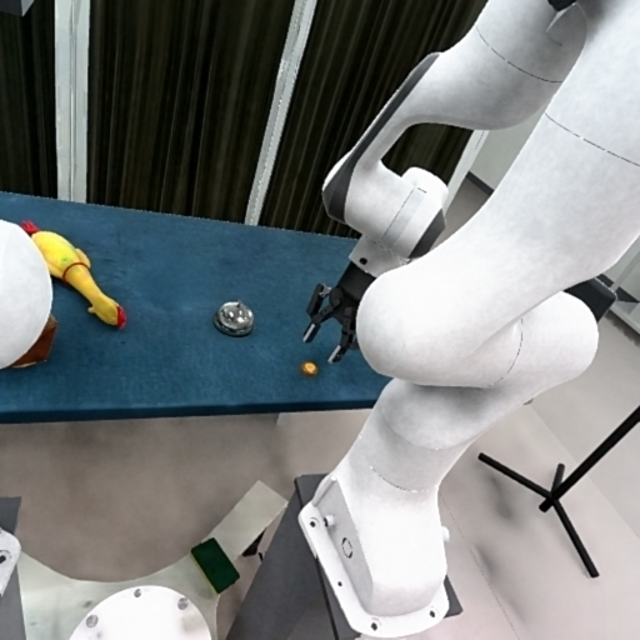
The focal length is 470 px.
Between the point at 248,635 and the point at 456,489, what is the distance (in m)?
1.05

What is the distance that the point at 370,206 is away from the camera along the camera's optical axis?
64.6 cm

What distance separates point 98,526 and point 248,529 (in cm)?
41.8

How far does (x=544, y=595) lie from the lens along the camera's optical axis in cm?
147.2

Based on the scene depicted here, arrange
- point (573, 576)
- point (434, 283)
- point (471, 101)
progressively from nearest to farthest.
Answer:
point (434, 283)
point (471, 101)
point (573, 576)

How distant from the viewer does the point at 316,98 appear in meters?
1.24

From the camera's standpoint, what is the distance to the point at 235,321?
86.5cm

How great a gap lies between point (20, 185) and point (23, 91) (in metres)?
0.23

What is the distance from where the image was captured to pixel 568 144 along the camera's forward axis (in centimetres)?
32.5

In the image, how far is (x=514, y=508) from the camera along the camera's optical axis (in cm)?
171.8

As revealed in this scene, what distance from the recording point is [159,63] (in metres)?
1.12

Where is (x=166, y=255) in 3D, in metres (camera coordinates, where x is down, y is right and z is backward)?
(-0.139, -0.330, -1.018)

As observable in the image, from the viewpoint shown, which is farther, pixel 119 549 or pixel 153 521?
pixel 153 521

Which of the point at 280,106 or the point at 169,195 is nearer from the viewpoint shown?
the point at 280,106

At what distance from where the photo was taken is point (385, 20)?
3.711 feet

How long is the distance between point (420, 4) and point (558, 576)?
1727mm

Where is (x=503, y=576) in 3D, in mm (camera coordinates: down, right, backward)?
(805, 574, -1480)

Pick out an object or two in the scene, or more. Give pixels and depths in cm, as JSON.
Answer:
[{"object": "yellow rubber chicken", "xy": [61, 265], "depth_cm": 81.8}, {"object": "silver dome call bell", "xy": [229, 319], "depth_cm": 86.4}]
